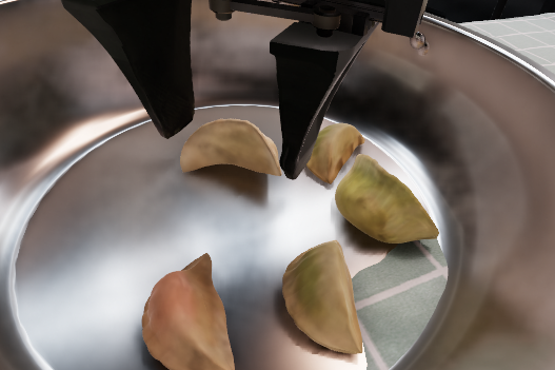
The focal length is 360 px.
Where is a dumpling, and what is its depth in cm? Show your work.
Pixel: (326, 309)
Edges: (310, 248), (328, 347)
Size in the image = sqrt((328 - 310)^2 + (347 - 248)^2) = 101 px
True size ≈ 3.6 cm
Depth = focal length * true size / size in the image = 360 * 3.6 / 101 = 12.8 cm
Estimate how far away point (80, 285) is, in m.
0.14
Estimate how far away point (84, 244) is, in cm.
15.6
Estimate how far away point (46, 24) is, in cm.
18.9
